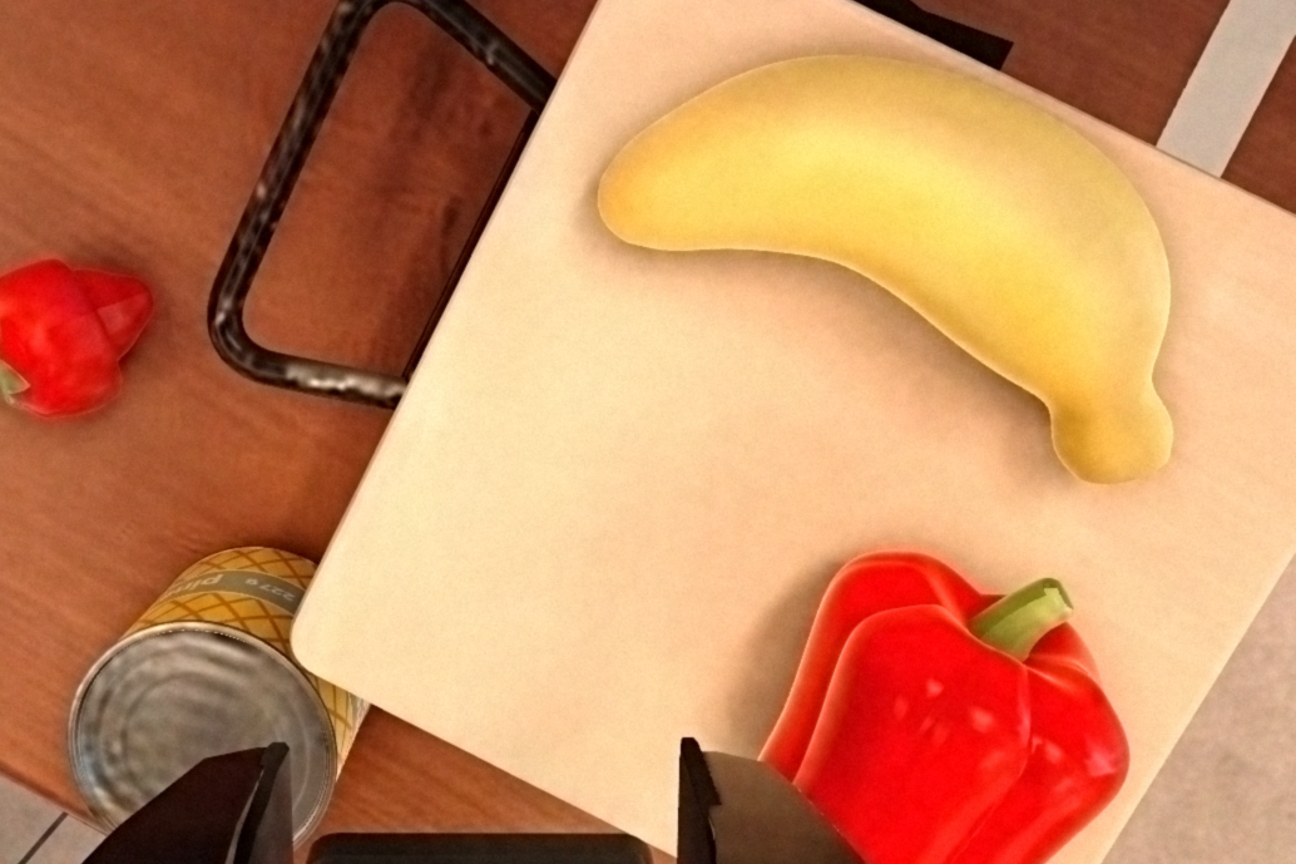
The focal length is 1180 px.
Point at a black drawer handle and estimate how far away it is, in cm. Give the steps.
Location: (307, 110)
Endpoints: (276, 387), (467, 1)
Size in pixels = √((467 − 276)² + (387 − 1)²) = 431 px
True size ≈ 9.5 cm
Distance from the camera = focal length × true size ÷ size in pixels = 1180 × 9.5 ÷ 431 = 26.0 cm
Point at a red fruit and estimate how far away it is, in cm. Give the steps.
Location: (78, 337)
Endpoints: (38, 416), (71, 269)
Size in pixels = √((71 − 38)² + (416 − 269)²) = 151 px
True size ≈ 3.7 cm
Distance from the camera = focal length × true size ÷ size in pixels = 1180 × 3.7 ÷ 151 = 28.9 cm
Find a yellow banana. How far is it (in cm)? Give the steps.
Location: (929, 231)
Endpoints: (689, 100), (1160, 347)
Size in pixels = √((1160 − 689)² + (347 − 100)²) = 532 px
True size ≈ 7.7 cm
Distance from the camera = focal length × true size ÷ size in pixels = 1180 × 7.7 ÷ 532 = 17.1 cm
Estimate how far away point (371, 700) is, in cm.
22.1
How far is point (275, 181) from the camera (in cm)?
26.4
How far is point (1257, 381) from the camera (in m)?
0.196
